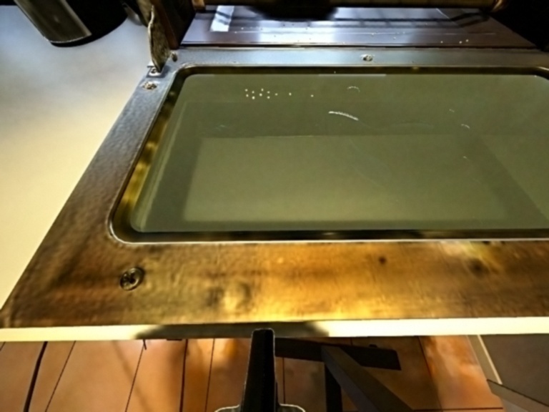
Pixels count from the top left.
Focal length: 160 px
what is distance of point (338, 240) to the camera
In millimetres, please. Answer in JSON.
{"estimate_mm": 67}

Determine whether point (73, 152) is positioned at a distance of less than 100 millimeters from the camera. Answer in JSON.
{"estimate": false}

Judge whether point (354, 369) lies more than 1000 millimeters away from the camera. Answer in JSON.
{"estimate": false}

